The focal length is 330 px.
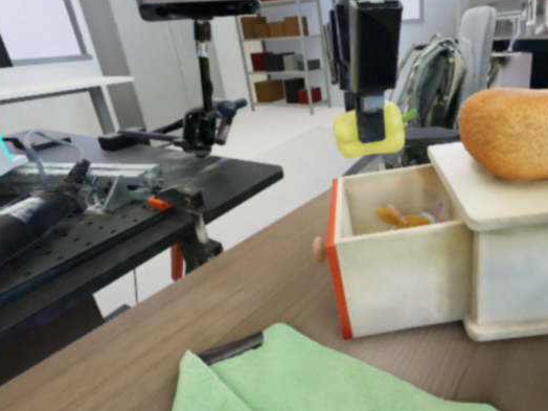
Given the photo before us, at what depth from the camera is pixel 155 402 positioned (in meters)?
0.294

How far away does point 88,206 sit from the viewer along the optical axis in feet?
1.799

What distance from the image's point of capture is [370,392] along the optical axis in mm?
239

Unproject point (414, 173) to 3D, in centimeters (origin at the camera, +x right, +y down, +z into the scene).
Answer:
(14.6, -3.3, 30.8)

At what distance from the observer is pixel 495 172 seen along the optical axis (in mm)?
211

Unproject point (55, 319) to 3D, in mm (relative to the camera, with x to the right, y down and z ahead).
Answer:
(-220, 113, 500)

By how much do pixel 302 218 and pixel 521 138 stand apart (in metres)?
0.309

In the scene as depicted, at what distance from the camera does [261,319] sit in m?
0.328

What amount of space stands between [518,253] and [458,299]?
0.207ft

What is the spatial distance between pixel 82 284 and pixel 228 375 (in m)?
0.206

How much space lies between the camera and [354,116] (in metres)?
0.250

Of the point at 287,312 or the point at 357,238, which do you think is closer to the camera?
the point at 357,238

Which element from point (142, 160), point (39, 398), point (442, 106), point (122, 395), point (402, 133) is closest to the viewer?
point (402, 133)

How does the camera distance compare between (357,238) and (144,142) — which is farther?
(144,142)

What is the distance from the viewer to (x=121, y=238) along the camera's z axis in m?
0.477

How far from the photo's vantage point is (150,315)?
375mm

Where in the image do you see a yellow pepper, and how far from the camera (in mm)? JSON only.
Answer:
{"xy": [348, 139], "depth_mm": 252}

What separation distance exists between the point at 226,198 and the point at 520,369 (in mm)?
412
